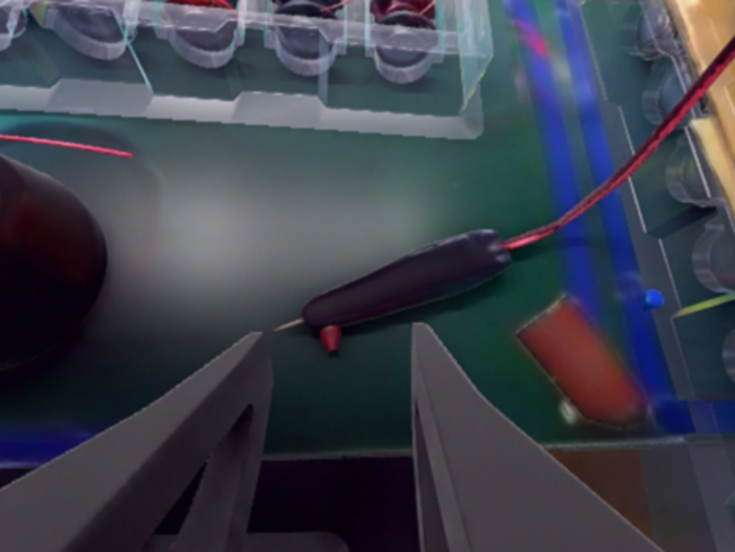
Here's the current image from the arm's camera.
Tell me: the spot at pixel column 294, row 529 or the yellow strip at column 715, row 160, which is nearer the camera? Tell me briefly. Answer: The yellow strip at column 715, row 160.
Tell me: the spot at pixel column 392, row 529 or the orange-red block at column 590, row 361, which is nearer the camera? Answer in a sentence. Answer: That's the orange-red block at column 590, row 361.
Tell me: the spot at pixel column 601, row 394 or the spot at pixel column 539, row 102, which is nearer the camera? Answer in a sentence. Answer: It's the spot at pixel column 601, row 394.
Is the spot at pixel column 345, row 301 more remote from the camera than the spot at pixel column 356, row 465? Answer: No.
What's the distance to the spot at pixel column 271, row 380 from the camera position? No need to be exact. Answer in a sentence. Answer: I'd say 11 cm.
What is the true 3D distance from the orange-red block at column 590, row 361 to the yellow strip at column 715, row 160? No need to be exact. Tell me briefly. Answer: Around 12 cm, point to point.
